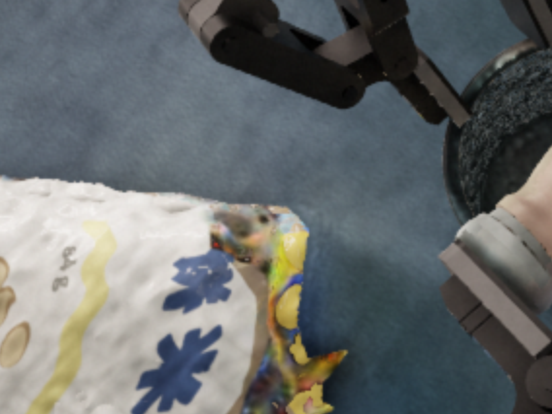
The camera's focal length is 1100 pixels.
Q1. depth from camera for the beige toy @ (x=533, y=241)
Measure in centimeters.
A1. Approx. 26.2cm

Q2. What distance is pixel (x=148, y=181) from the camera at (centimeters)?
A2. Approx. 50.9cm

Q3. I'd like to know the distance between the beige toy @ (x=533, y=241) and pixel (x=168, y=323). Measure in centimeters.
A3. Approx. 22.3cm

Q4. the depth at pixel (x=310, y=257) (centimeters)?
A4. Approx. 48.3cm

